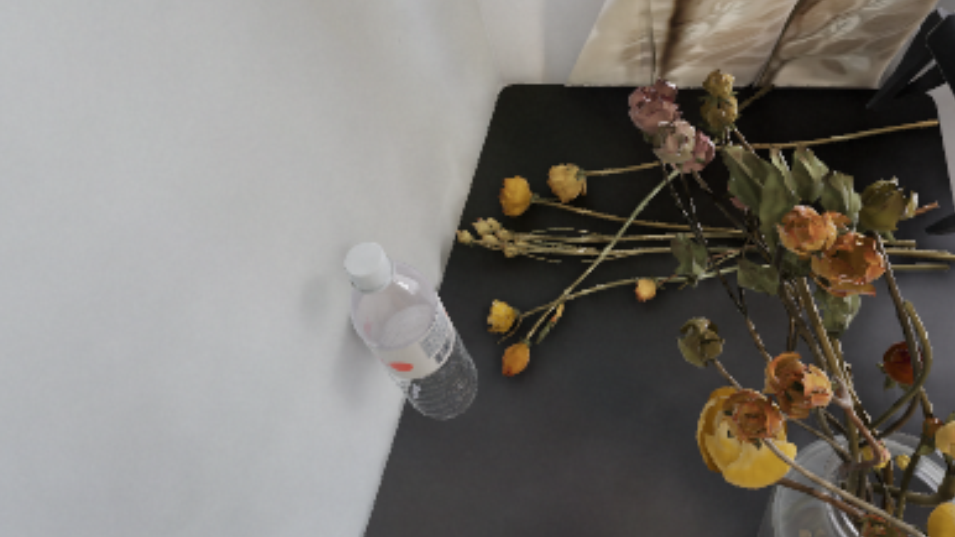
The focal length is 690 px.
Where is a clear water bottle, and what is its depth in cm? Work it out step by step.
Position in the image: (404, 330)
Endpoints: (383, 365), (451, 321)
Size in pixels = √((451 - 383)² + (365 - 321)²) = 81 px
Actual size ≈ 6.0 cm
Depth = focal length × actual size / size in pixels = 690 × 6.0 / 81 = 51.1 cm
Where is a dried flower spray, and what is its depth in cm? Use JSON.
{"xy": [651, 107], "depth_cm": 26.7}
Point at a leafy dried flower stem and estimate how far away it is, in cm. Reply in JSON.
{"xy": [760, 179], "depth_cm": 23.8}
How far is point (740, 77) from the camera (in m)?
0.72
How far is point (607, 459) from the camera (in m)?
0.55
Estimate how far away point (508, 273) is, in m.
0.68
